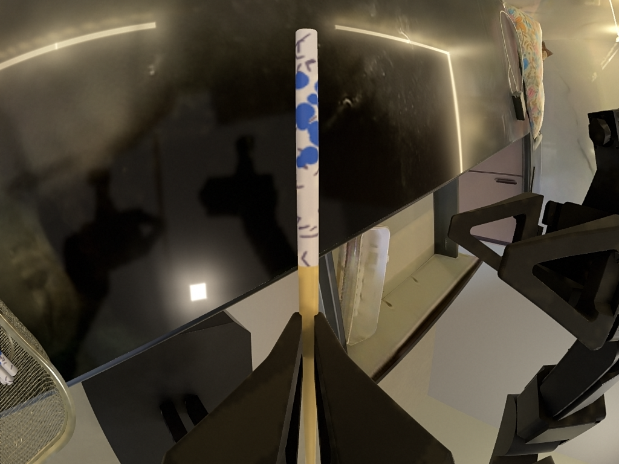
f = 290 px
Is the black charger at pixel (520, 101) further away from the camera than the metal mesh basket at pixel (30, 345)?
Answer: yes
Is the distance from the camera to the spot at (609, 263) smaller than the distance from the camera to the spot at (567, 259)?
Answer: yes
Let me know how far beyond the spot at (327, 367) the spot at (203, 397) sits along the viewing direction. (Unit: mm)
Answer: 808 mm
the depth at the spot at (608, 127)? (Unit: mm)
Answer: 100 mm
